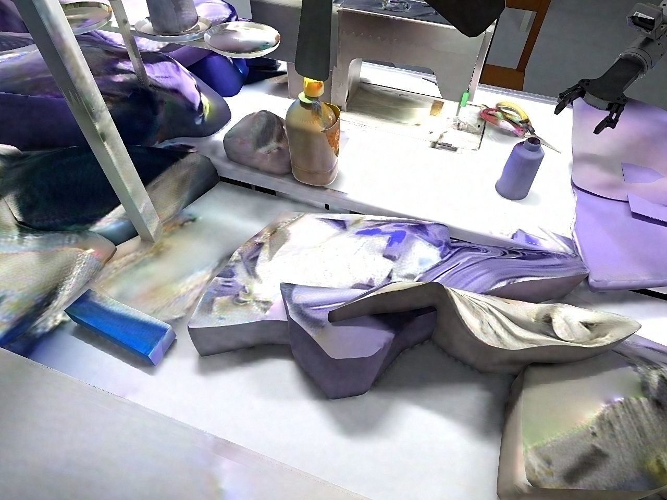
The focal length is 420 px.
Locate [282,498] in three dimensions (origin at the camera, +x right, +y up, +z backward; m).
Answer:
(-0.060, -0.290, -0.494)

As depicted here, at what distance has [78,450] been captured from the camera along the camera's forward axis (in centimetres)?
52.4

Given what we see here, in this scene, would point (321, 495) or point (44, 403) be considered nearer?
point (321, 495)

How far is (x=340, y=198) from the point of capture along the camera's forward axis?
0.825 meters

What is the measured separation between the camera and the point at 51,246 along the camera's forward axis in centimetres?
70.6

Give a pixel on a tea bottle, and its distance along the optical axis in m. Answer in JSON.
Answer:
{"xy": [319, 140], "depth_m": 0.741}

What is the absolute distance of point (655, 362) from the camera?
0.587 m

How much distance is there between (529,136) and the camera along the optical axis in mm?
939

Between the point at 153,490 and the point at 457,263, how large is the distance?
52.6 centimetres

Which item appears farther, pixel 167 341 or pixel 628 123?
pixel 628 123

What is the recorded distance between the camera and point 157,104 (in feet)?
2.765

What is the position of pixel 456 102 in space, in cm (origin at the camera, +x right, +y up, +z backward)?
(29.8, 35.6, -102.7)

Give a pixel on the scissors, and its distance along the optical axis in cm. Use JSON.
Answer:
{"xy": [526, 125], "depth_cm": 94.9}

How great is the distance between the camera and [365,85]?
3.520 ft

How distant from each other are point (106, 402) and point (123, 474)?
3.91 inches

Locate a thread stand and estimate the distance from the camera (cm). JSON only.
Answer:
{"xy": [243, 42], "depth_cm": 68.6}

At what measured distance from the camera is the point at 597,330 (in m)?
0.579

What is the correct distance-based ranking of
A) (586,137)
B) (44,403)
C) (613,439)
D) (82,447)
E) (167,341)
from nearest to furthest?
(613,439) → (82,447) → (44,403) → (167,341) → (586,137)

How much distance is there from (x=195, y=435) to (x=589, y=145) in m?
0.925

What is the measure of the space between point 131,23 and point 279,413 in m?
0.892
